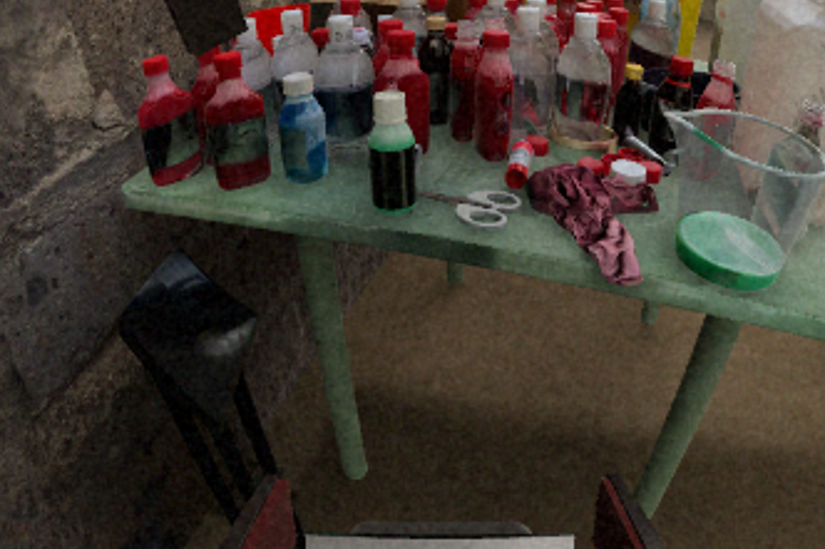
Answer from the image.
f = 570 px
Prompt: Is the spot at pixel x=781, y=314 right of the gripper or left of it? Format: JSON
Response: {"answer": "right"}

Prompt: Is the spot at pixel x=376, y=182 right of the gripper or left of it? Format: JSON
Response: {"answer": "left"}

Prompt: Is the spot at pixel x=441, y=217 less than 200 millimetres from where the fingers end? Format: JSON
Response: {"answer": false}

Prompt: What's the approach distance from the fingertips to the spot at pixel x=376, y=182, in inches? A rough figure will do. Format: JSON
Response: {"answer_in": 17}

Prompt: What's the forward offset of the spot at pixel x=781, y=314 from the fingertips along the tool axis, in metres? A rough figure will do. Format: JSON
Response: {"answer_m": 0.32}

